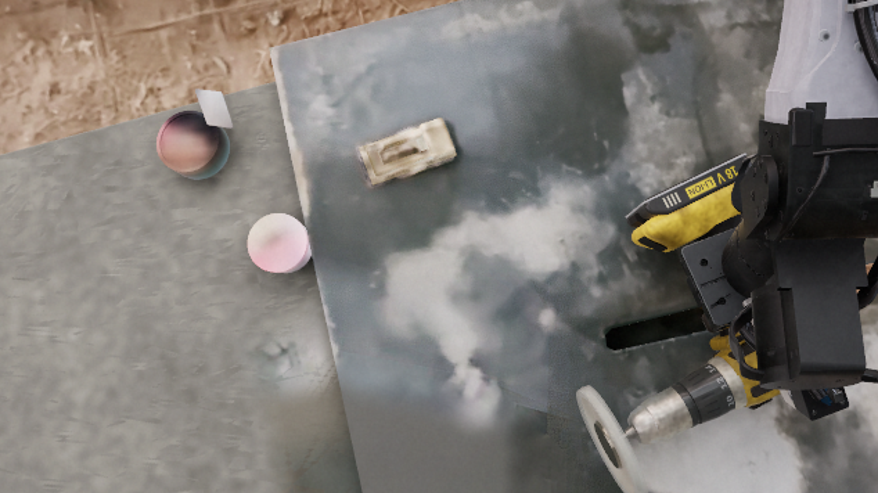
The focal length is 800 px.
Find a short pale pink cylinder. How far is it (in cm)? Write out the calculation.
Location: (284, 244)
Edge pixels: (247, 243), (308, 243)
Span in the image = 308 − 247 = 61 px
Real span ≈ 5.5 cm
Depth = focal length × real span ÷ span in the image = 800 × 5.5 ÷ 61 = 72.1 cm
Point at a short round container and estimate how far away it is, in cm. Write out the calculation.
Location: (191, 143)
Edge pixels: (170, 168), (227, 109)
Span in the image = √((227 − 170)² + (168 − 109)²) = 82 px
Real span ≈ 7.4 cm
Depth = focal length × real span ÷ span in the image = 800 × 7.4 ÷ 82 = 72.2 cm
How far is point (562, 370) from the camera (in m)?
0.70
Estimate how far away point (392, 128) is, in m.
0.73
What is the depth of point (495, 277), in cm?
71.1
